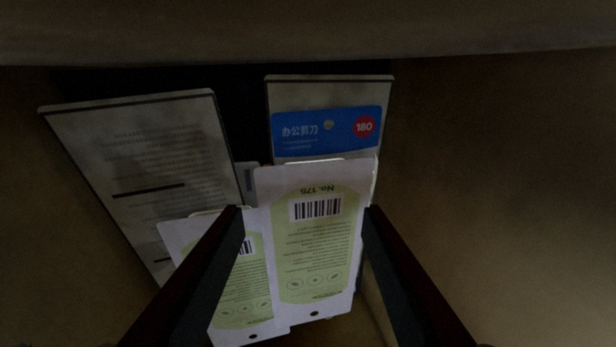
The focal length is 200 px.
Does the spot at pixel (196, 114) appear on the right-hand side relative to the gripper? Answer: nope
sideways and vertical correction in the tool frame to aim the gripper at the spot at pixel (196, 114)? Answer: 6.7 cm to the left, 5.0 cm up
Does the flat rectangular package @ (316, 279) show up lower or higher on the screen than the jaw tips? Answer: lower
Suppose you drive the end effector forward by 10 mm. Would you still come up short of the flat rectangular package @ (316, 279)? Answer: yep
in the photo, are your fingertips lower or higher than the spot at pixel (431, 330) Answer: higher
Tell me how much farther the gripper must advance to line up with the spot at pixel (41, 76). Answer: 3.8 cm
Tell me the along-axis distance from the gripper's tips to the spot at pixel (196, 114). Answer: 3.5 cm
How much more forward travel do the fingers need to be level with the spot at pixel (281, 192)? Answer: 2.4 cm
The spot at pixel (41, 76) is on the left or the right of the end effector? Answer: left
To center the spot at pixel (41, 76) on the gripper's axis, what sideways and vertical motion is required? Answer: 15.5 cm to the left, 7.1 cm up
